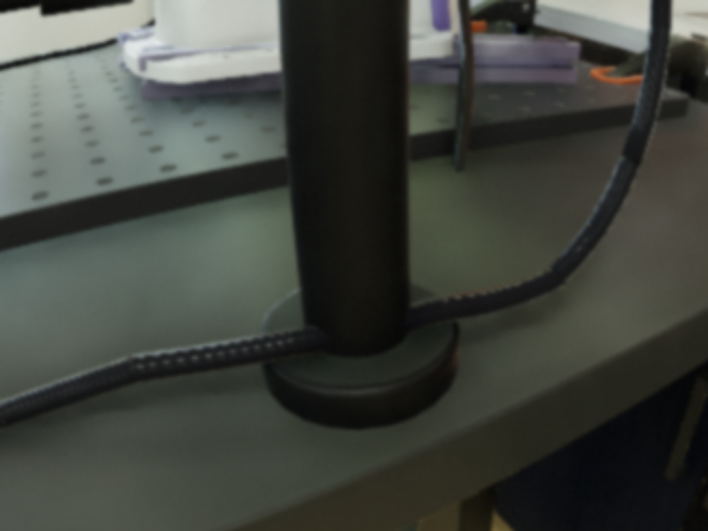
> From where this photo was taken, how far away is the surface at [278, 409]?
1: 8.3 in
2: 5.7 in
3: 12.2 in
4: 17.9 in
2
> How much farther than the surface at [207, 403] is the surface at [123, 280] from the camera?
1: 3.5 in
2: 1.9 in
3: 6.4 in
2
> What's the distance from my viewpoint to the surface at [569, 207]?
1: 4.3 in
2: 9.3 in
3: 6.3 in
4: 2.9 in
2
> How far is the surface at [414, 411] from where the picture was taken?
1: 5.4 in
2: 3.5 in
1
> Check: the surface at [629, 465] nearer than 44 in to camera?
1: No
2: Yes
2
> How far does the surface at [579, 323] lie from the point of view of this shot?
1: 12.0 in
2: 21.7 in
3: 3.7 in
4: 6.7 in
4
